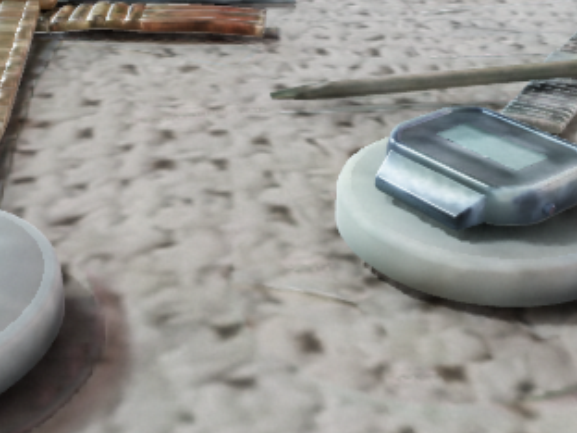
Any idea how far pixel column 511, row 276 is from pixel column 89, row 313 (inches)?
2.7 inches.
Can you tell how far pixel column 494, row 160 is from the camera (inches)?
6.6 inches.
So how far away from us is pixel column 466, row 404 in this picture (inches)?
5.4 inches.
